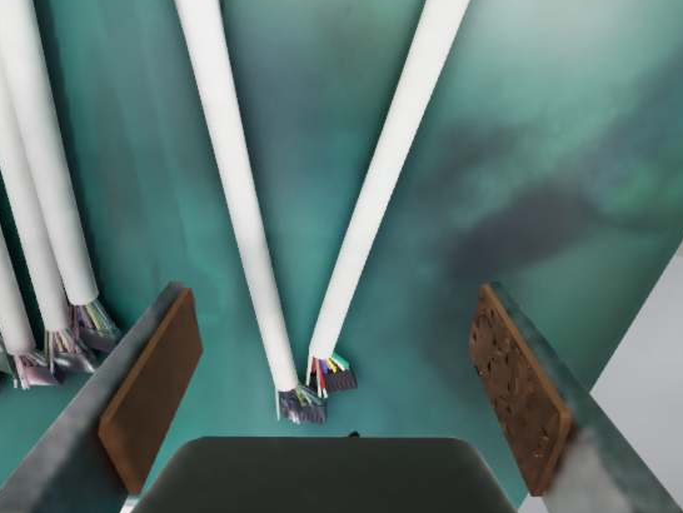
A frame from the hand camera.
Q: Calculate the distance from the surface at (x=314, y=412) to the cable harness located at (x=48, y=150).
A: The distance is about 173 mm.
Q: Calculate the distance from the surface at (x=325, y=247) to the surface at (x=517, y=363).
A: The distance is about 107 mm.
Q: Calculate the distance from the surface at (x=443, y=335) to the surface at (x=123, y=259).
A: The distance is about 163 mm.
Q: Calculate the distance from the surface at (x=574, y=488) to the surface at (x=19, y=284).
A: The distance is about 236 mm.
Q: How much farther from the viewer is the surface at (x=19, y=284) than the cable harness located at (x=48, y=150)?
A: About 45 mm.
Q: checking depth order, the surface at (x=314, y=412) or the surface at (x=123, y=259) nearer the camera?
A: the surface at (x=123, y=259)
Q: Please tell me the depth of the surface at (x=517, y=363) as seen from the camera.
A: The surface at (x=517, y=363) sits about 94 mm away.
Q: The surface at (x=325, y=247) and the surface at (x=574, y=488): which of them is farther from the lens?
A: The surface at (x=325, y=247) is the farther one.
